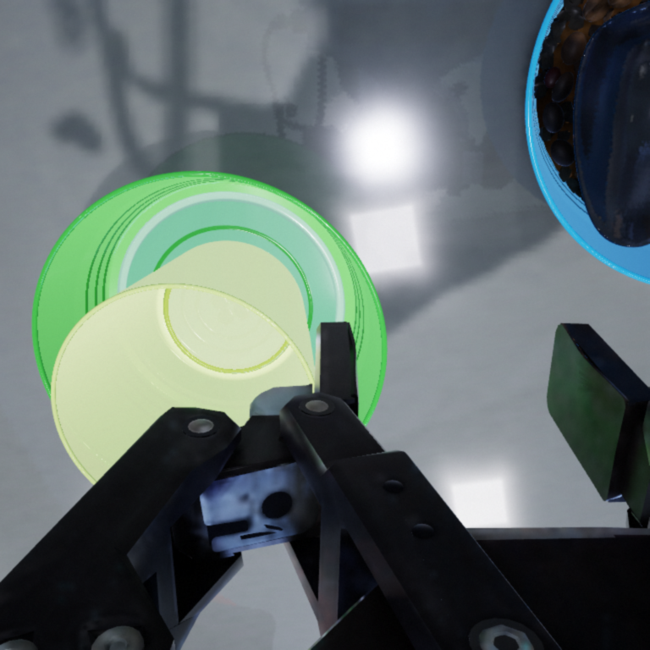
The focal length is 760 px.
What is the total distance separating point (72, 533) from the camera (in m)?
0.092

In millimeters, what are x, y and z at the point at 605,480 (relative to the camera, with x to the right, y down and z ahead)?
(52, 29, 140)

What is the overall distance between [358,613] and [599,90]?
207 millimetres

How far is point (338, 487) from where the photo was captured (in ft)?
0.317

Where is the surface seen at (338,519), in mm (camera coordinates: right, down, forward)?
(2, 25, 98)

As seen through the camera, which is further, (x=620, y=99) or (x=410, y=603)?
(x=620, y=99)

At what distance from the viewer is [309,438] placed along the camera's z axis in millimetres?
112

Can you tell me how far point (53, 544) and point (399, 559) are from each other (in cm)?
4.1

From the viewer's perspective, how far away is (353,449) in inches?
4.32

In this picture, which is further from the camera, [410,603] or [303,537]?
[303,537]

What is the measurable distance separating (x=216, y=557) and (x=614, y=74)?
0.203 m

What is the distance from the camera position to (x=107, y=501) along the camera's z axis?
0.098 meters

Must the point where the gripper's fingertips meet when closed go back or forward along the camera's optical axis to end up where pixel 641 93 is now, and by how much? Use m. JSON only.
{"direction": "forward", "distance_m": 0.077}

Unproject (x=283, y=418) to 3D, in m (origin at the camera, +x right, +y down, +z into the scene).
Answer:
(-0.007, 0.015, 0.120)

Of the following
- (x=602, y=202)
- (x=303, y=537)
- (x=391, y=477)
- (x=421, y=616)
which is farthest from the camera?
(x=602, y=202)

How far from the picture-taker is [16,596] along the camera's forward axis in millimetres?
82

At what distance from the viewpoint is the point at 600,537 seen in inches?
3.87

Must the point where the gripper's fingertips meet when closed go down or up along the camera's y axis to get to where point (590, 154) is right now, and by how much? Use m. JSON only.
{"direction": "up", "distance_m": 0.062}

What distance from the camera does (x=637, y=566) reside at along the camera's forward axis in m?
0.092

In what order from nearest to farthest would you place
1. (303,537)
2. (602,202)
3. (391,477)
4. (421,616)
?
(421,616) → (391,477) → (303,537) → (602,202)

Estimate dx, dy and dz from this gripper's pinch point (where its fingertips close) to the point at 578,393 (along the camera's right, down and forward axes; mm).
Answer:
(23, 6, -19)

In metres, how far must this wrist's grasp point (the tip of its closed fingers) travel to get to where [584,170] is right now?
0.105

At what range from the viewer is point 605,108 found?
24.4 centimetres

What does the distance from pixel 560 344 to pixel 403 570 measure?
3.76 inches

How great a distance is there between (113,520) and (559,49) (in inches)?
8.71

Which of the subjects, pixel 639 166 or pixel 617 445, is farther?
pixel 639 166

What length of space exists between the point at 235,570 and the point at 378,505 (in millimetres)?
42
